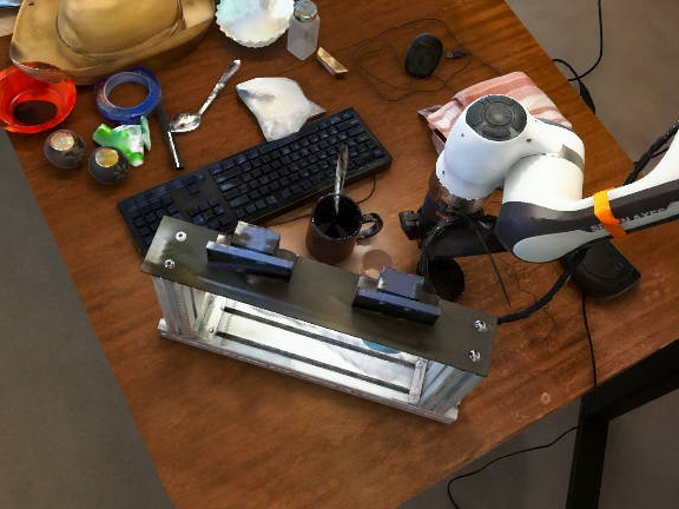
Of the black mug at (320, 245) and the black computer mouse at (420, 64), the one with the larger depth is the black computer mouse.
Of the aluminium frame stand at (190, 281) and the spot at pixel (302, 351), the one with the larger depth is the spot at pixel (302, 351).
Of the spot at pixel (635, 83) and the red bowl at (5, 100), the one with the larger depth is the spot at pixel (635, 83).
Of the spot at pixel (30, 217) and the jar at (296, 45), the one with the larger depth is the spot at pixel (30, 217).
